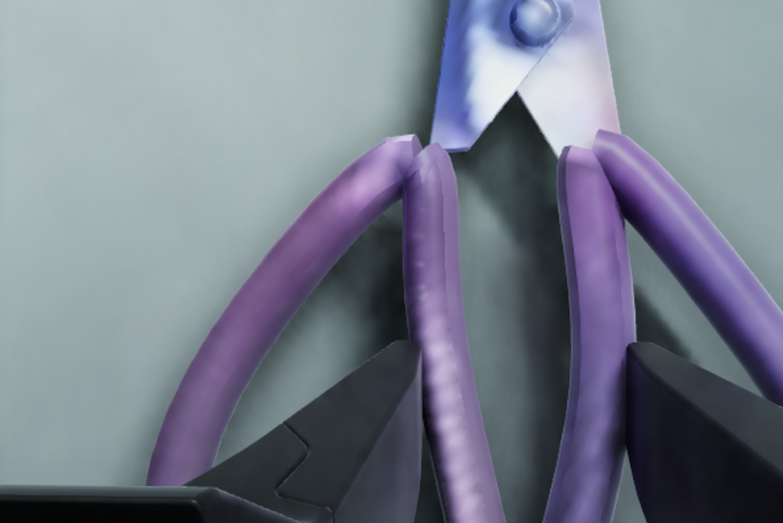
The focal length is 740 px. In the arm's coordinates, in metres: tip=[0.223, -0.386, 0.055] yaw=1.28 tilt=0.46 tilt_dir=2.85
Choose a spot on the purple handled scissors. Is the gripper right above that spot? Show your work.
Purple handled scissors: at (511, 11)
Where the gripper would land: (500, 373)
Offset right in the image: about 0.001 m
Offset up in the image: about 0.055 m
Image right, in the arm's axes = (cos(yaw), sin(yaw)) = (cos(1.28), sin(1.28)) = (0.287, 0.958)
Image up, in the arm's axes = (-sin(yaw), cos(yaw)) = (-0.958, 0.287)
Move = offset right * image right + offset up * image up = 0.001 * (0.287, 0.958) + 0.055 * (-0.958, 0.287) = (-0.052, 0.017) m
Target = tip + move = (0.223, -0.386) + (-0.052, 0.017) = (0.171, -0.369) m
Distance to move = sqrt((-0.052)^2 + 0.017^2) = 0.055 m
Lined up (within 0.02 m)? 0.055 >= 0.02, so no
